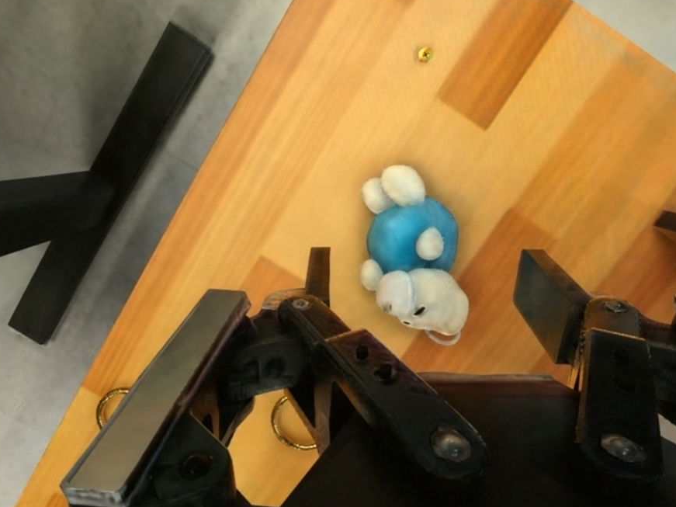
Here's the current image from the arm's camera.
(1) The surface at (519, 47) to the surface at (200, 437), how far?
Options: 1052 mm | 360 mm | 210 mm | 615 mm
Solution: 210 mm
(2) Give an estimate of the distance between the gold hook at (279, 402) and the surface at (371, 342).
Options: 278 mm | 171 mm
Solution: 171 mm
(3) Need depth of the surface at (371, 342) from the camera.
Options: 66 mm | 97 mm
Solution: 97 mm
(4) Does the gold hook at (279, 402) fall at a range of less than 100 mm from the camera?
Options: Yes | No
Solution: No
